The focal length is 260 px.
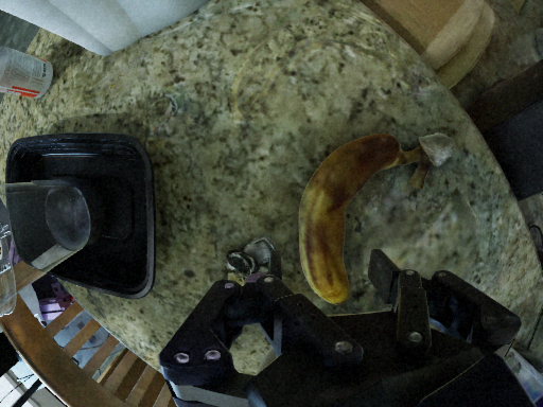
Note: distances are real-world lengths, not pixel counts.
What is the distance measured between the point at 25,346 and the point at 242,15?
20.55 inches

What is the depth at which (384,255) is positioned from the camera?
147 mm

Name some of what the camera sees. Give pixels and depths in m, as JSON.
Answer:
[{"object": "chair", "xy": [51, 373], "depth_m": 0.222}]

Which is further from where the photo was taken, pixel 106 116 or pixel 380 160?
pixel 106 116

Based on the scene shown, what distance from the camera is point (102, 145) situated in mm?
188

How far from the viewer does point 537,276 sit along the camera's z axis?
241mm

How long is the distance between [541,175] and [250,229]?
0.39 m

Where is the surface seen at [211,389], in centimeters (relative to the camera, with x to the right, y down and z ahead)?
(-1.8, 5.7, 6.2)

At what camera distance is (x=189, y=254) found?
0.24 m

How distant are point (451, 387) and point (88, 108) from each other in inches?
12.67

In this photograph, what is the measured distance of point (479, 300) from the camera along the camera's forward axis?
82 millimetres

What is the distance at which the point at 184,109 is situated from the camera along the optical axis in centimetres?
21.5

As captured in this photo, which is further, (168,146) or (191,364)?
(168,146)

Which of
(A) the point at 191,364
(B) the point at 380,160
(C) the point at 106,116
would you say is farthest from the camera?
(C) the point at 106,116

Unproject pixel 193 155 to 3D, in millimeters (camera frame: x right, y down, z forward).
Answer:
(-71, -44, 222)

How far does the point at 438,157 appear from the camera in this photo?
194 mm

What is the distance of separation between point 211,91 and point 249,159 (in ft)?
0.24

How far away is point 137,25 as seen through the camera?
180 mm
